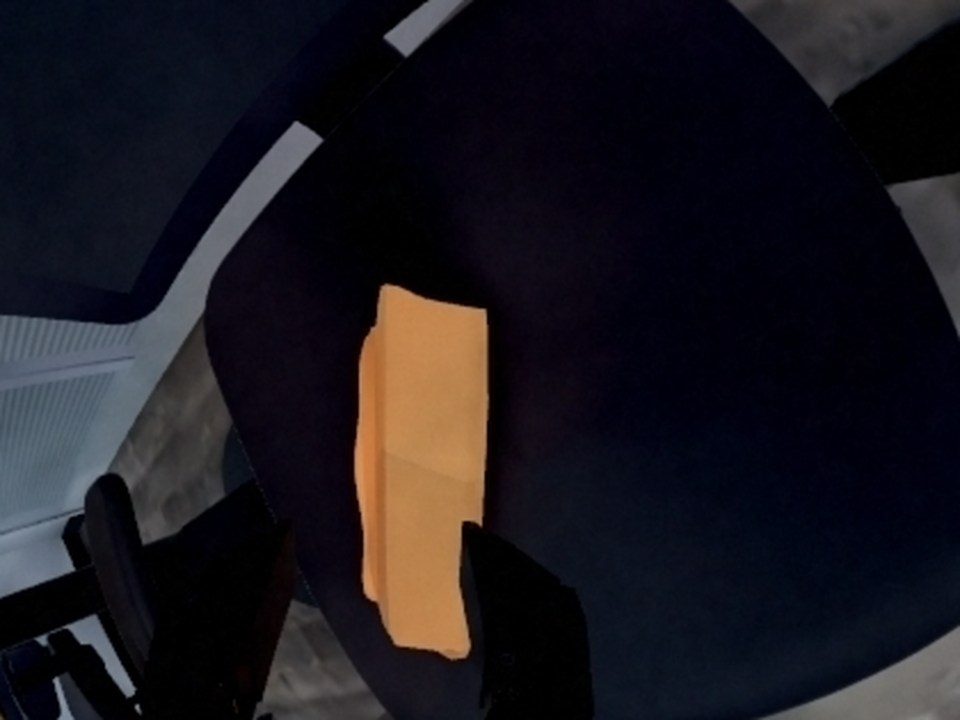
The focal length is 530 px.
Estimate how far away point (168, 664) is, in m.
0.111
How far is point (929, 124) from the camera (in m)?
0.117
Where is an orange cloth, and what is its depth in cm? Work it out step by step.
Position in the image: (403, 476)
Opposite edges: (354, 467), (484, 474)
Apparent span = sqrt((484 - 354)**2 + (474 - 467)**2) = 130 px
Real span ~ 7.3 cm
Depth = focal length * real span / apparent span = 530 * 7.3 / 130 = 29.8 cm
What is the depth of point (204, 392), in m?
1.212
